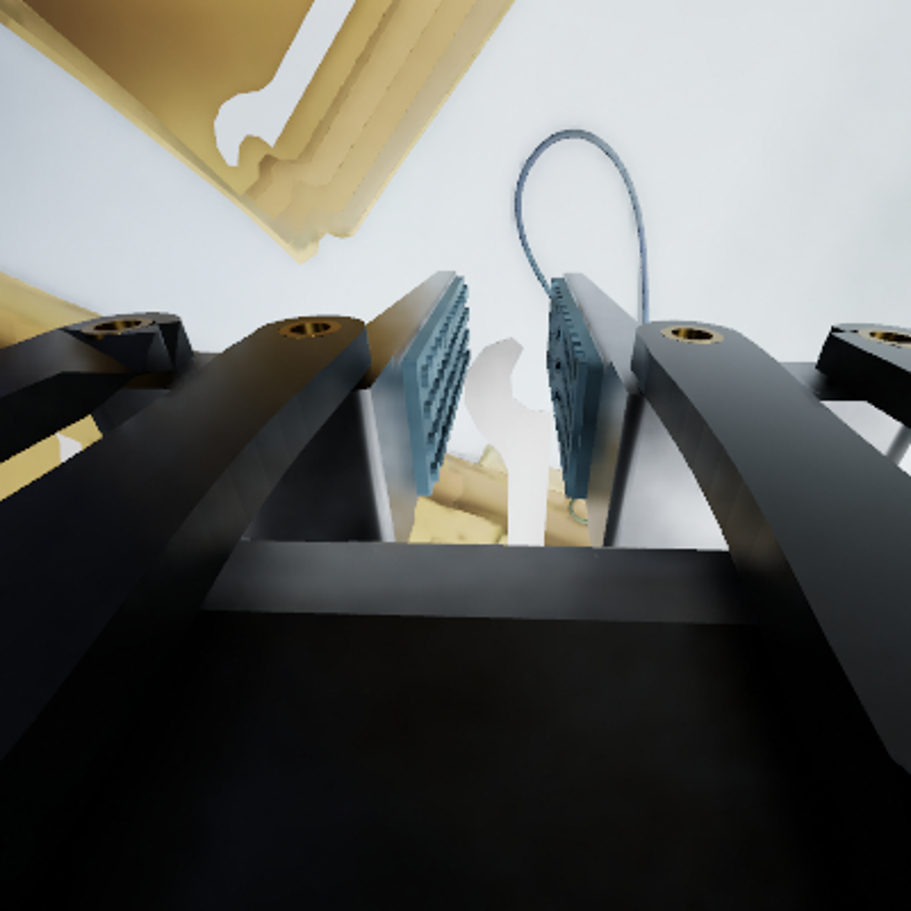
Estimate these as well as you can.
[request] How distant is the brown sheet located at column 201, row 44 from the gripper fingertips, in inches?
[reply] 7.5 in from the fingertips.
